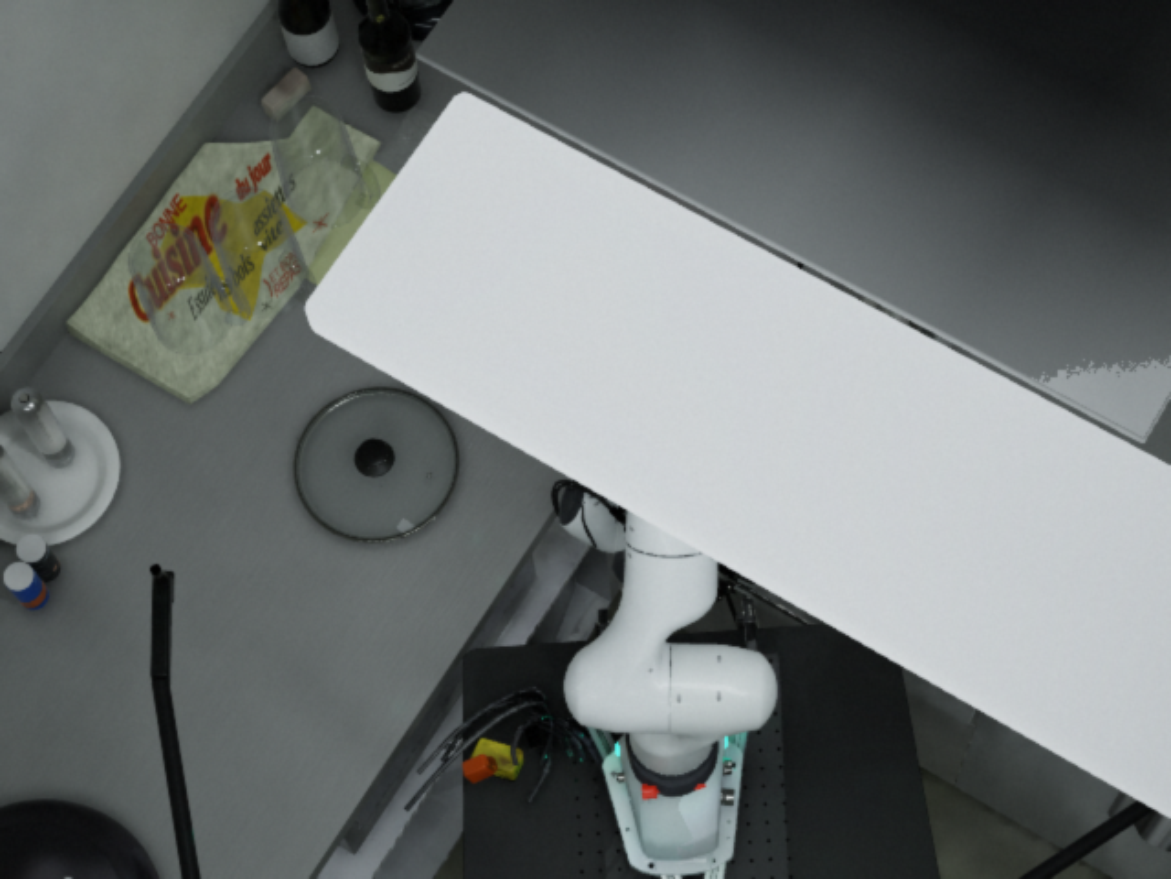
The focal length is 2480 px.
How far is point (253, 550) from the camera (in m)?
3.548
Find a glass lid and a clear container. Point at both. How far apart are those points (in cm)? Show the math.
Glass lid: at (363, 475), depth ≈ 354.9 cm
Clear container: at (299, 138), depth ≈ 355.0 cm
Gap in the image plane ≈ 49.0 cm
Depth gap = 355.0 − 354.9 = 0.1 cm
Straight-line distance = √(gap in the image plane² + depth gap²) = √(49.0² + 0.1²) = 49.0 cm
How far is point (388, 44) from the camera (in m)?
3.629
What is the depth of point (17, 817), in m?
3.366
